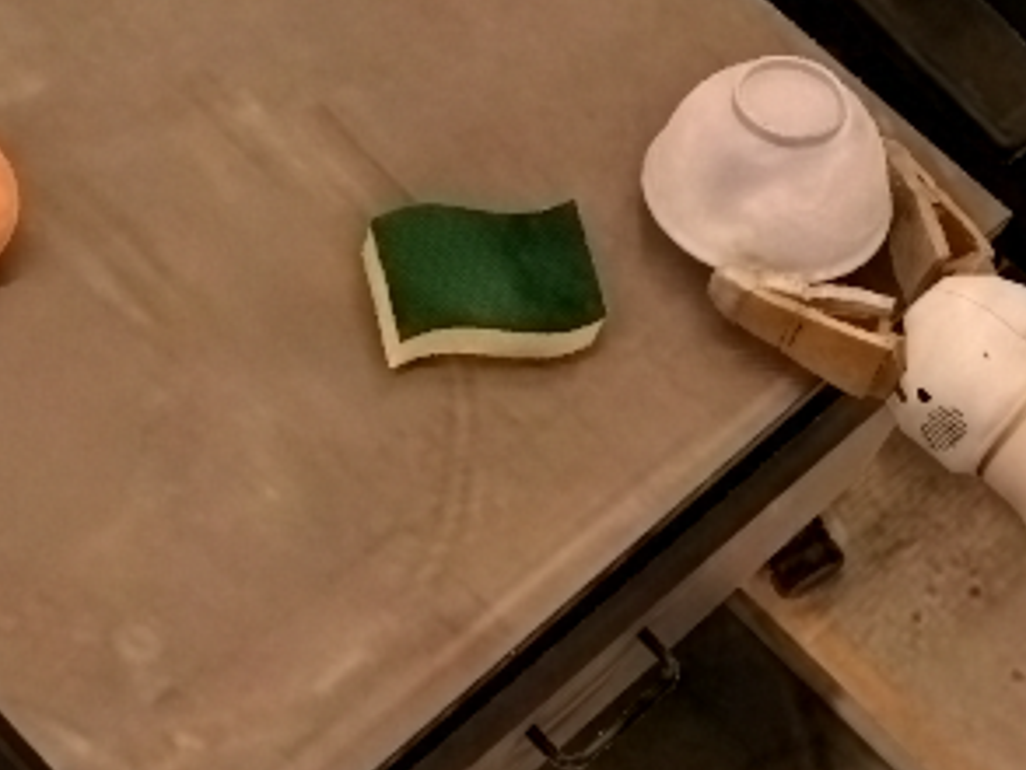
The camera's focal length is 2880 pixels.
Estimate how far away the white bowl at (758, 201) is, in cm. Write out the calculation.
Actual size ≈ 12.1 cm
Opposite edges: (689, 94), (861, 265)
Apparent size = √((861 - 689)² + (265 - 94)²) = 243 px
Distance = focal length · actual size / apparent size = 2880 · 12.1 / 243 = 143.4 cm
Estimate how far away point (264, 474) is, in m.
1.345
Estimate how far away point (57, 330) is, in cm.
136.8
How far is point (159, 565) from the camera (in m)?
1.303
